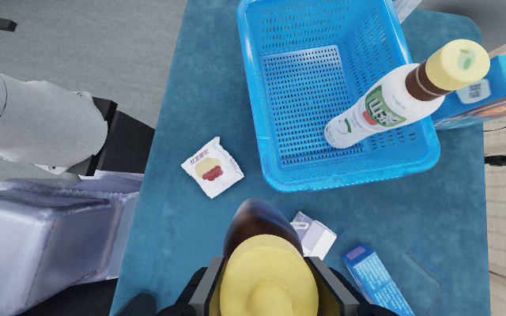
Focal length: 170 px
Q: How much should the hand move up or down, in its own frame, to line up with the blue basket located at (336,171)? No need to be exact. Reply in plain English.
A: For the arm to point straight at the blue basket located at (336,171), its up/down shift in the tool frame is 6 centimetres up.
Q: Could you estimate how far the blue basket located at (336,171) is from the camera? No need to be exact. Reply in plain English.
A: The range from the camera to the blue basket located at (336,171) is 28 centimetres.
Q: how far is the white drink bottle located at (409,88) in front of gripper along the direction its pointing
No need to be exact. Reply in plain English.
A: The approach-axis offset between the TCP and the white drink bottle located at (409,88) is 7 centimetres.
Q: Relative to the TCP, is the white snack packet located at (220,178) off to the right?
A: No.
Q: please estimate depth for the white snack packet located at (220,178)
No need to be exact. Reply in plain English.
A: The estimated depth of the white snack packet located at (220,178) from the camera is 33 centimetres.
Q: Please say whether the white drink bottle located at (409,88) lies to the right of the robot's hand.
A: Yes.
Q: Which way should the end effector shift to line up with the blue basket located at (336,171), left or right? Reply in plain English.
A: With respect to the fingers, the blue basket located at (336,171) is located on the right.
